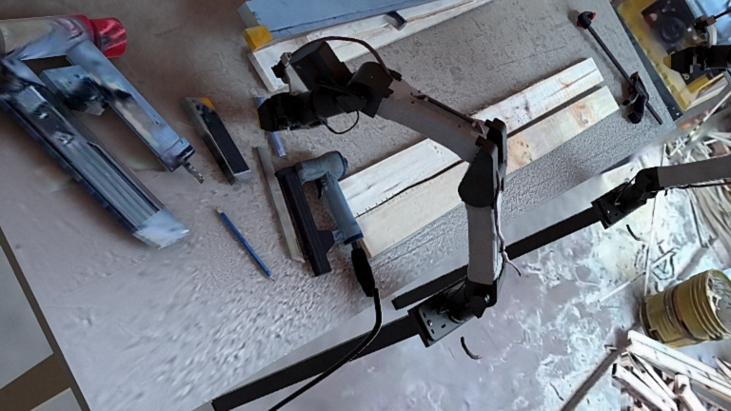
By my estimate, the black bar clamp at (637, 87) is 8.6 ft from the camera.
The actual distance between the black bar clamp at (637, 87) and the pale board at (461, 4) is close to 2.5 ft.
Measured from the camera, the pale board at (461, 4) is 7.1 ft away.
The z-distance from the camera to point (709, 32) is 6.8 ft.
